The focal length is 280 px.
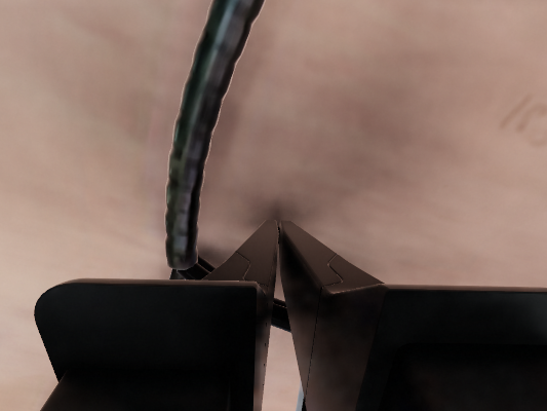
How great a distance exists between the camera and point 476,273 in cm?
13.2

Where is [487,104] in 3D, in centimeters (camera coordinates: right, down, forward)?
(7.2, -3.4, 9.9)

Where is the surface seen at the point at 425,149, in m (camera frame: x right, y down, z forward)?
(0.054, -0.020, 0.105)

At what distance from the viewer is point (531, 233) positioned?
12.3cm

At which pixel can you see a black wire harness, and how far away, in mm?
(194,115), 81 mm

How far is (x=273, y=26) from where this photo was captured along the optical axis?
0.085 meters

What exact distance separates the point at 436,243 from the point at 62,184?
0.497 feet

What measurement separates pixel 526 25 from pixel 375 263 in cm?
9.4

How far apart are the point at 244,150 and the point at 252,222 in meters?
0.030

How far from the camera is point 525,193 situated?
0.115 m

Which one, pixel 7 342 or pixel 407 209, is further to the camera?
pixel 7 342

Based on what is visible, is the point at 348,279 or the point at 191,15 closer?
the point at 348,279

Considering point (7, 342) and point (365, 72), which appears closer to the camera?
point (365, 72)

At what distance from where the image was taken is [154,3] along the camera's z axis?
81 mm

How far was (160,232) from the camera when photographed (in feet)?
0.377

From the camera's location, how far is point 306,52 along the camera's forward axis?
3.51 inches

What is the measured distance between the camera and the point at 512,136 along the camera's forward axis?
0.104m

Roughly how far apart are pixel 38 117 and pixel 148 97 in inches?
1.53
